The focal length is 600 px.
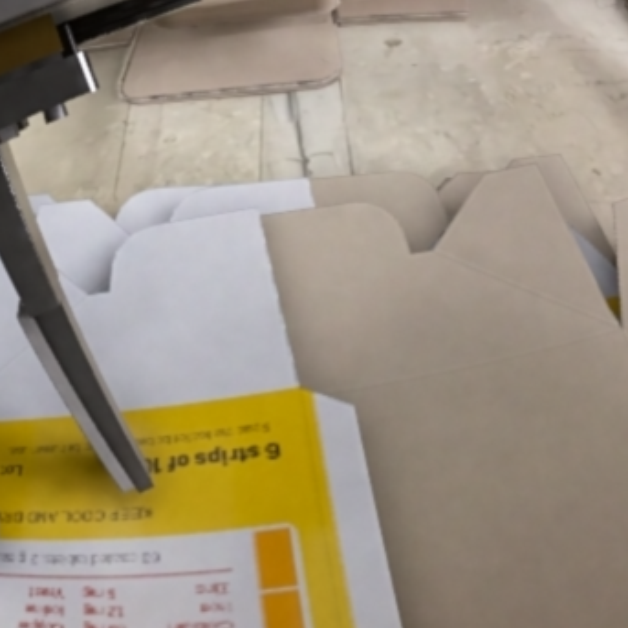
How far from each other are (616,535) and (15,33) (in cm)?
14.6

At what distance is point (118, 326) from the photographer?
6.03 inches

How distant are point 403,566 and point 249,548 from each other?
0.101 ft

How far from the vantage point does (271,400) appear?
13.6 centimetres

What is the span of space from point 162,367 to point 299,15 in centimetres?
20.3

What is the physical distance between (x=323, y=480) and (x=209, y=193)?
0.333ft

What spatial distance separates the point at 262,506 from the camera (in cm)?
12.2

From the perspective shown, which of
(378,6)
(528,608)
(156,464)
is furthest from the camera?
(378,6)

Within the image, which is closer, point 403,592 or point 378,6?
point 403,592

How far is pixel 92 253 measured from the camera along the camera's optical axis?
174 mm

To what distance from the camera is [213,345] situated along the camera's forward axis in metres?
0.147

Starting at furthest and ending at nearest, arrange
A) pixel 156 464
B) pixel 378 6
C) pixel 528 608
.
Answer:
1. pixel 378 6
2. pixel 156 464
3. pixel 528 608

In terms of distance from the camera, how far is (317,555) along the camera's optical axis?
4.49 inches

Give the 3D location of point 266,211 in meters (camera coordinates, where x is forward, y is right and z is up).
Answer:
(0.180, -0.015, 0.031)

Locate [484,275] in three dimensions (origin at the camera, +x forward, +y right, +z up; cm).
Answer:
(15.9, 4.6, 1.0)

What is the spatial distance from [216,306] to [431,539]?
78 mm

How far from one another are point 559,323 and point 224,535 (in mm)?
97

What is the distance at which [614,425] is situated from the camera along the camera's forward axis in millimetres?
129

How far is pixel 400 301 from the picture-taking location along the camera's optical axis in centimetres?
15.6

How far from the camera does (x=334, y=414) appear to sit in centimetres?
13.3

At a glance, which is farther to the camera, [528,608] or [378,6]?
[378,6]

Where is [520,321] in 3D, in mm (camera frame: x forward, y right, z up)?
(149, 53, -3)

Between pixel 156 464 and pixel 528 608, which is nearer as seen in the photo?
pixel 528 608
